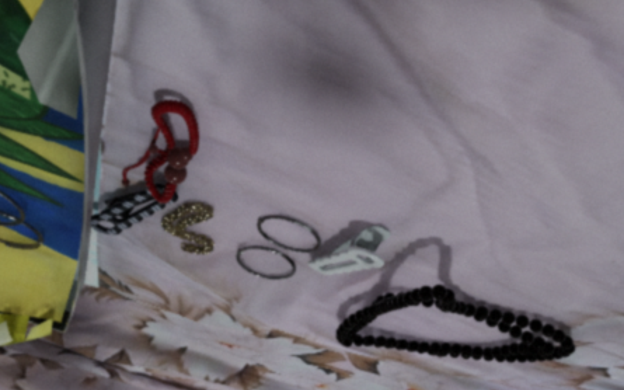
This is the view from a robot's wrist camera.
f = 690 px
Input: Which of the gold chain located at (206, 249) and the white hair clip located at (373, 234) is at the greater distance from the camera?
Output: The gold chain.
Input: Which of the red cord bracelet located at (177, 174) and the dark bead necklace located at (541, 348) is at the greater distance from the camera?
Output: The dark bead necklace.
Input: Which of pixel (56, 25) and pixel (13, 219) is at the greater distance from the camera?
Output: Pixel (13, 219).
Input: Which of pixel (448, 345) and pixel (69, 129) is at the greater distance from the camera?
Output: Pixel (448, 345).
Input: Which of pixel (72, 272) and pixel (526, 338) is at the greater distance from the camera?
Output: Pixel (72, 272).
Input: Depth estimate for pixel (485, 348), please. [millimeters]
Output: 362 mm.
